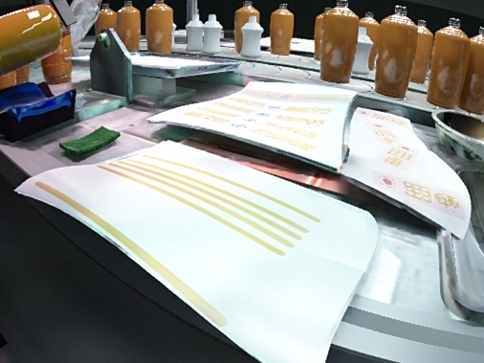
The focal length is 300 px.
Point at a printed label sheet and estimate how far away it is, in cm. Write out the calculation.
Location: (298, 120)
Edge pixels: (168, 111), (342, 134)
Span in the image = sqrt((342 - 168)^2 + (134 - 111)^2) = 176 px
True span ≈ 23.2 cm
Depth = focal length * true span / span in the image = 300 * 23.2 / 176 = 39.5 cm
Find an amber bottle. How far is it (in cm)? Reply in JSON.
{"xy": [0, 42], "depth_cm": 29.1}
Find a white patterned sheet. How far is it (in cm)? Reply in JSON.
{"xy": [389, 143], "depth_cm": 34.7}
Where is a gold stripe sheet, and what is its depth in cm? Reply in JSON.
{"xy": [243, 260], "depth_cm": 15.8}
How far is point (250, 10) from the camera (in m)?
0.970
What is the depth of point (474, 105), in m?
0.492
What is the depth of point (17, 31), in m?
0.309
